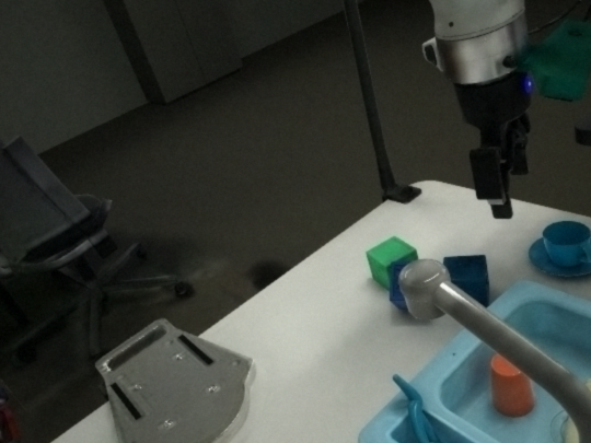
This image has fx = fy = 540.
distance camera the blue mug at x=576, y=236
Give it in millimetres. Answer in JSON.

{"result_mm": 737}

What's the range from the camera to the surface at x=467, y=222, in millimetres? Answer in JSON.

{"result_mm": 877}

1000 mm: is the grey metal plate at x=182, y=384 farther than that from the camera? Answer in JSON.

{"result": false}

Has the surface at x=511, y=353 got more than 400 mm of space between it and the camera? Answer in JSON.

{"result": false}

Has the surface at x=583, y=232 got more than 1000 mm of space between it and the camera? Answer in JSON.

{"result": false}

